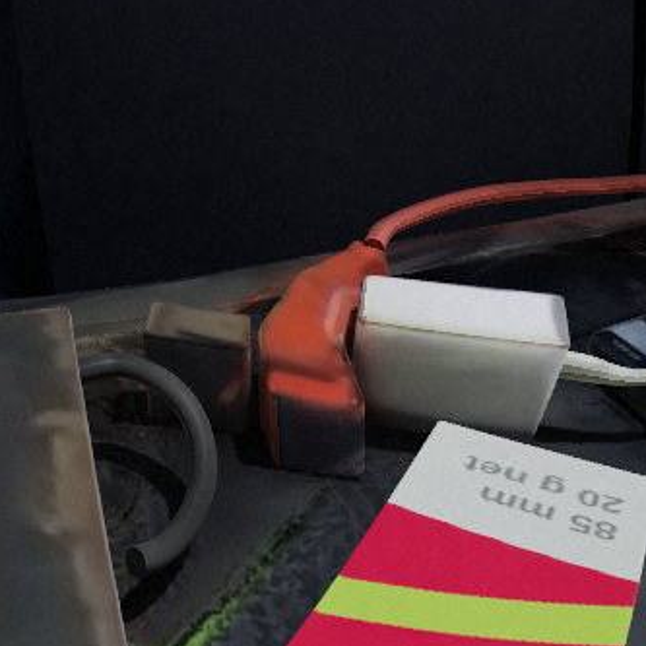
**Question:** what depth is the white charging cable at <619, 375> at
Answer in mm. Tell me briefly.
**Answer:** Roughly 181 millimeters.

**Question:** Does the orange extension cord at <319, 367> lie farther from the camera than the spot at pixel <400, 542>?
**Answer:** yes

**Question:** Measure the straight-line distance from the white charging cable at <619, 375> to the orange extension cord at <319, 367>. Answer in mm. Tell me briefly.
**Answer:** The distance is about 86 millimeters.

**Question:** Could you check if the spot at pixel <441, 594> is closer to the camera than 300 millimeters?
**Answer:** yes

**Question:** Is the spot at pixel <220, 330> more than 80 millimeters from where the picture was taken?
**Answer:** yes

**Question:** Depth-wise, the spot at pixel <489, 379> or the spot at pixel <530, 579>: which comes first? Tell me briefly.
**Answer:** The closer one is the spot at pixel <530, 579>.

